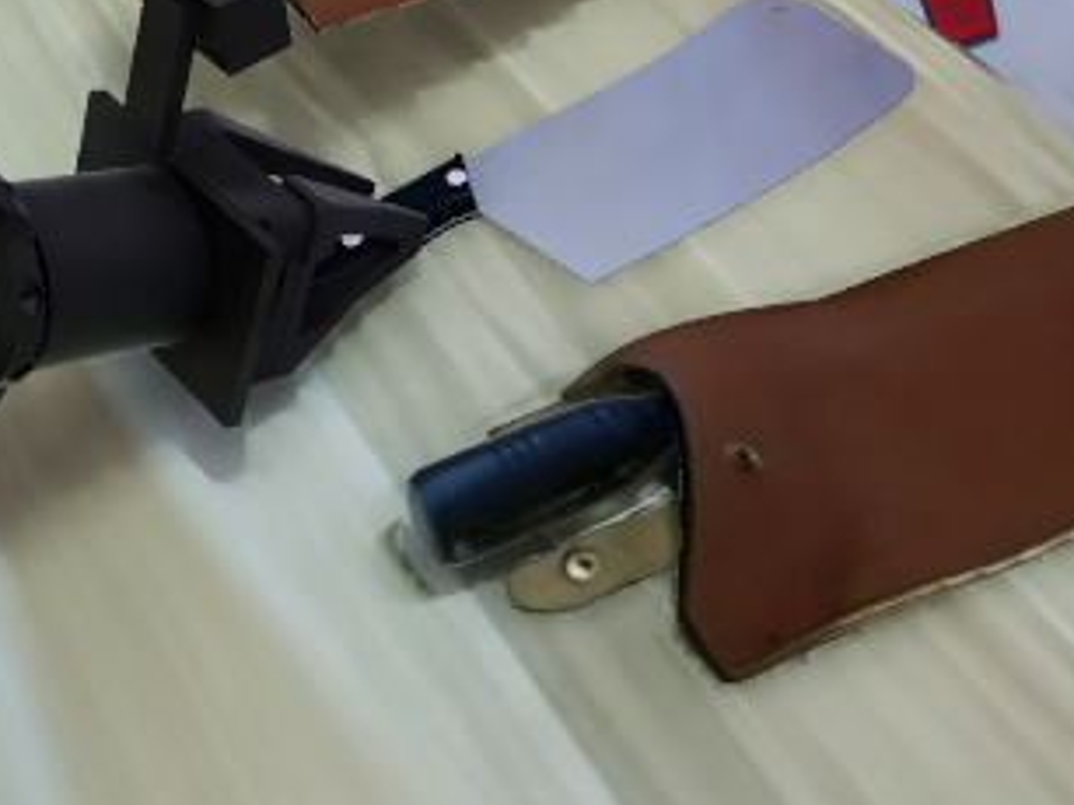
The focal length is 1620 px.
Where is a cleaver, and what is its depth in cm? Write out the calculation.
Location: (512, 470)
Opposite edges: (416, 528), (667, 416)
Apparent span = sqrt((667 - 416)**2 + (528 - 416)**2) = 275 px
Real span ~ 8.6 cm
Depth = focal length * real span / apparent span = 1620 * 8.6 / 275 = 50.7 cm
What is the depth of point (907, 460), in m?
0.50
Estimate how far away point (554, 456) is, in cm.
48.6
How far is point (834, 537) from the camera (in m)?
0.48
